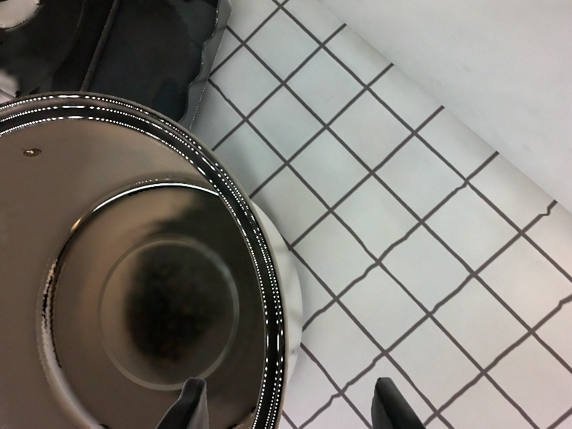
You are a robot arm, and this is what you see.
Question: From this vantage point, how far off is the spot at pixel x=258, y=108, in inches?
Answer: Roughly 12.4 in from the viewpoint.

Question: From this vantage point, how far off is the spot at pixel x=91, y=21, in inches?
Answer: Roughly 13.7 in from the viewpoint.

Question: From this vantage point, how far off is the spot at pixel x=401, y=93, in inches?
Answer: Roughly 11.7 in from the viewpoint.

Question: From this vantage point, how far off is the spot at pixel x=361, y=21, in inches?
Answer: Roughly 11.3 in from the viewpoint.

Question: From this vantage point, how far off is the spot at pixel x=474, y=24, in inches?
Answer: Roughly 7.9 in from the viewpoint.

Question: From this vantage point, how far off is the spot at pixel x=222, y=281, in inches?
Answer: Roughly 11.9 in from the viewpoint.

